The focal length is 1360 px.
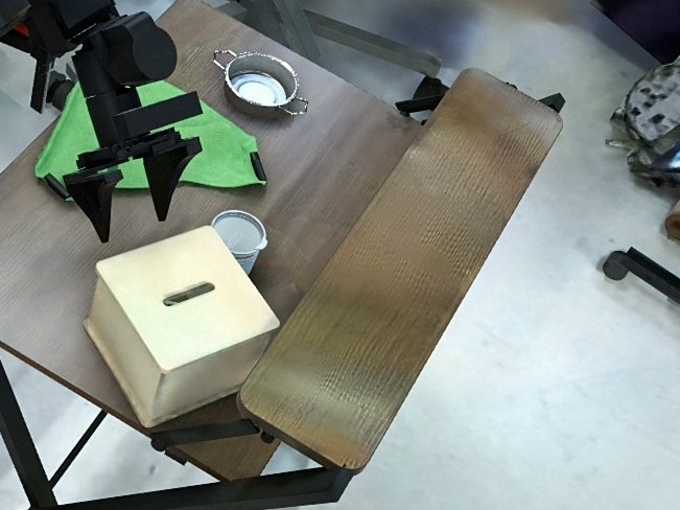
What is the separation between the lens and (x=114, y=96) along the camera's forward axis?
56.23 inches

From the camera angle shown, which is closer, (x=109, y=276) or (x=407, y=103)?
(x=109, y=276)

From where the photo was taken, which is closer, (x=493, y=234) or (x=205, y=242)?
(x=205, y=242)

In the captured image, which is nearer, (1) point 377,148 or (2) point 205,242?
(2) point 205,242

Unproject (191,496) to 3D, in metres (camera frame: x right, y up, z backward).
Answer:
(-0.157, -0.256, -1.440)

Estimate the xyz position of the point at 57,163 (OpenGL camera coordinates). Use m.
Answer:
(-0.337, 0.109, -1.613)

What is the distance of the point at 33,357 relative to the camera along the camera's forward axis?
4.733 ft

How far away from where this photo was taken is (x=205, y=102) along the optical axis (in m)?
1.750

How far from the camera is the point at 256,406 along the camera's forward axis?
1329mm

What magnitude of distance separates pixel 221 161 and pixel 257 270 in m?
0.165

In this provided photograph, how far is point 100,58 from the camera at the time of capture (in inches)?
55.05

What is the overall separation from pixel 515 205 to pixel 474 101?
16.7cm

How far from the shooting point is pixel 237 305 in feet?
4.662

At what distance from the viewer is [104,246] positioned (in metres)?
1.562

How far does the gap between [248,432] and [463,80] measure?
598mm

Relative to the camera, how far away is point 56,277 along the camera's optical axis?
4.972 ft

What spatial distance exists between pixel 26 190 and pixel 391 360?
1.603ft
